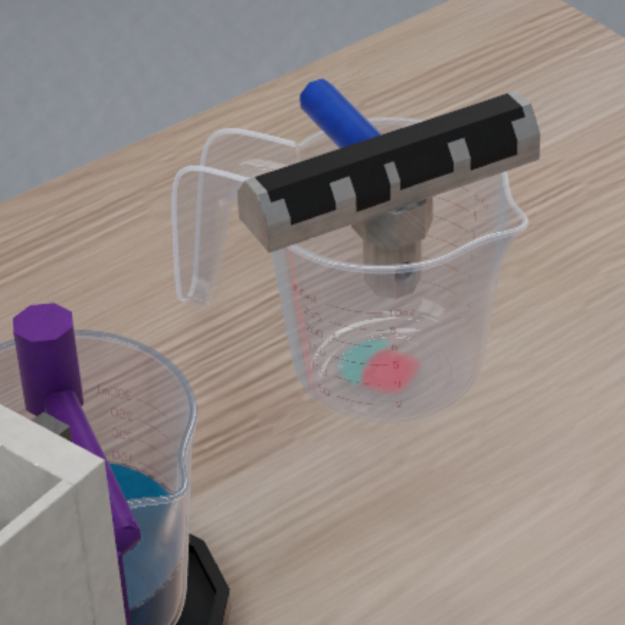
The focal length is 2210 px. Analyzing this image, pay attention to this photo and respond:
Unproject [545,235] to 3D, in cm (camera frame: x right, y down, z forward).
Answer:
(9.8, -3.2, 92.6)

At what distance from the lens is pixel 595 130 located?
0.98 metres

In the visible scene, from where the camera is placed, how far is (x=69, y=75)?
237.8 centimetres

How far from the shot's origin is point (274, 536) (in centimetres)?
79.4

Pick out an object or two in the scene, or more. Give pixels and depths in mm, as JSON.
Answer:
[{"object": "sooty burner", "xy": [412, 166], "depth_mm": 788}]

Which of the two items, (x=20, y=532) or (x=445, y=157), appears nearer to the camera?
(x=20, y=532)

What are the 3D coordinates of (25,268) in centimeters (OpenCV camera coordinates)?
(-11.9, -1.8, 92.1)

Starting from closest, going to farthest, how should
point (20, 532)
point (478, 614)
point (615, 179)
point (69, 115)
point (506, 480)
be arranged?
point (20, 532), point (478, 614), point (506, 480), point (615, 179), point (69, 115)

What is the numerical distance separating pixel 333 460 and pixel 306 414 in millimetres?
28

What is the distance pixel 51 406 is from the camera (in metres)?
0.68

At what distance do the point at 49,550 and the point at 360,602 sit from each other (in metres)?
0.21

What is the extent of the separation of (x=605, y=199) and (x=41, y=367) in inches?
13.60

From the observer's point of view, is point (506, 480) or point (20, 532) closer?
point (20, 532)

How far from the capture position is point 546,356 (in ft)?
2.84

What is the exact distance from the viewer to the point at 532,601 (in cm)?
76.5

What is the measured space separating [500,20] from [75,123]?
1296 millimetres

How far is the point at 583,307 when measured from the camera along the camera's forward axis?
0.89m

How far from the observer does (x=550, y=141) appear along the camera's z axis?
979mm
